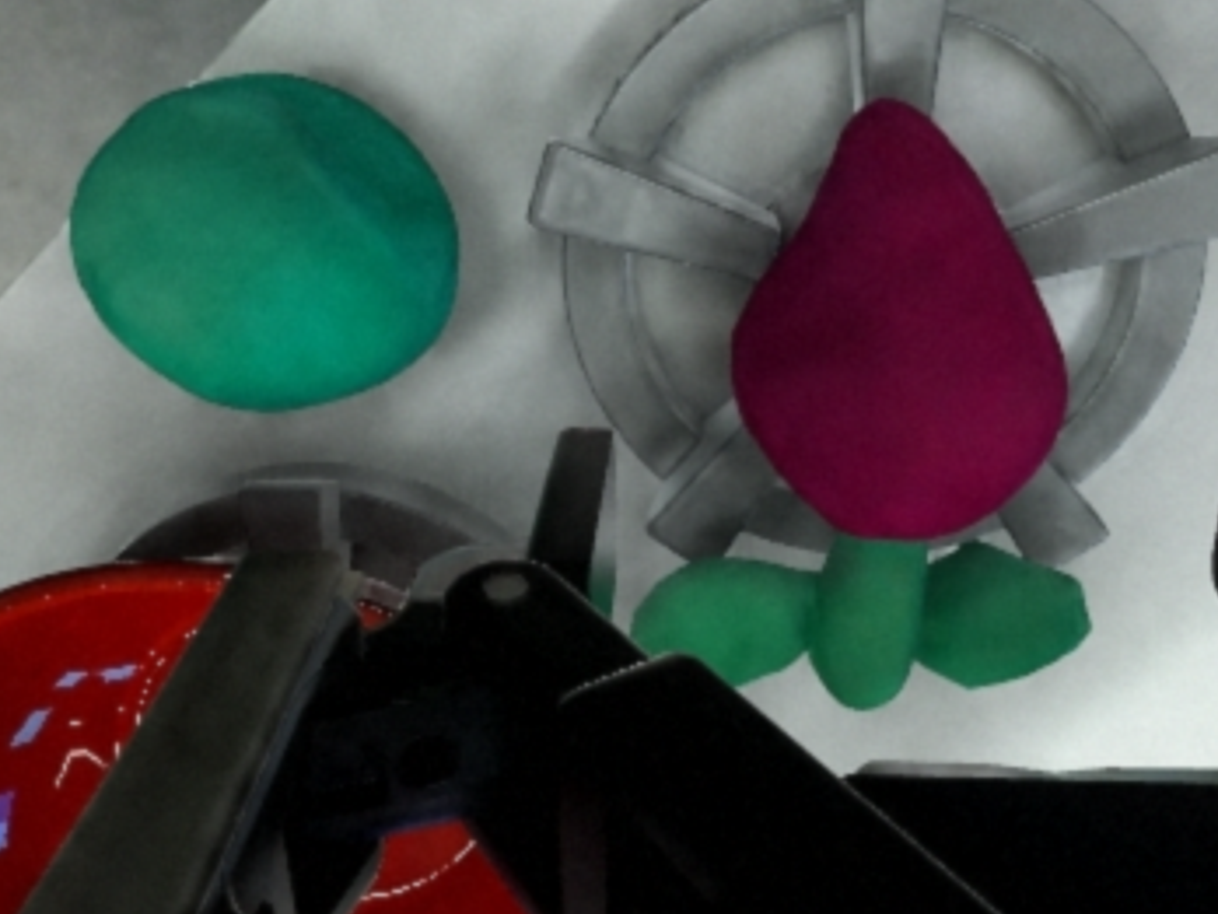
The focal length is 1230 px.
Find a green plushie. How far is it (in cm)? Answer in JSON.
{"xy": [232, 288], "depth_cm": 21.0}
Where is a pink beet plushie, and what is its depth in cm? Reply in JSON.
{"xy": [894, 257], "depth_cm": 20.0}
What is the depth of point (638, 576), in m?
0.291
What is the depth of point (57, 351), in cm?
27.7
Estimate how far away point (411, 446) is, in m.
0.282
